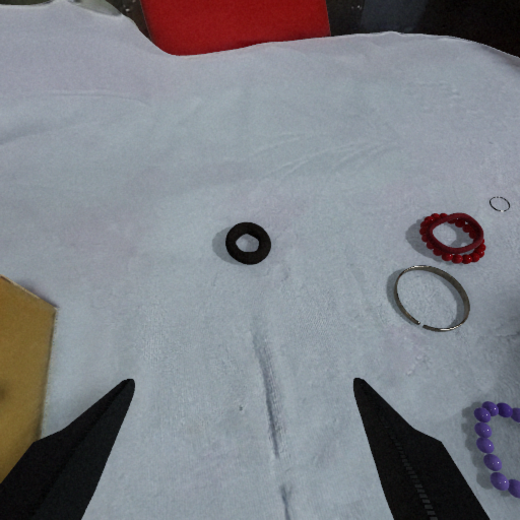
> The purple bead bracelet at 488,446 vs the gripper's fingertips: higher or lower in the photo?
Lower.
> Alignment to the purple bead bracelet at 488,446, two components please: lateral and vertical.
Right 16.0cm, down 10.0cm.
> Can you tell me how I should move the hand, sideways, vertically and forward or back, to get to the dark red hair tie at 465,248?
Right 20.2cm, up 0.2cm, forward 16.9cm.
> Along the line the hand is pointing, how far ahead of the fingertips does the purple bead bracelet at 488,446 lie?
4.6cm.
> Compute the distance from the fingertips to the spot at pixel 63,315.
21.1cm.
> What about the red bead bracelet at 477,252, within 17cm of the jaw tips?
No.
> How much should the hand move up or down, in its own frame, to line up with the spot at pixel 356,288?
Down 3.3cm.
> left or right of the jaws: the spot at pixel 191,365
Left.
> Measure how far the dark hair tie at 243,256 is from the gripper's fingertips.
17.2cm.
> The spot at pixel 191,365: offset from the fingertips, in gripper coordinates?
Left 5.0cm, down 7.8cm, forward 10.1cm.
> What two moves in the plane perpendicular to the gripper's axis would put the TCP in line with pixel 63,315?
Left 16.4cm, down 4.6cm.
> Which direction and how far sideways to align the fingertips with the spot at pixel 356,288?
Right 9.7cm.
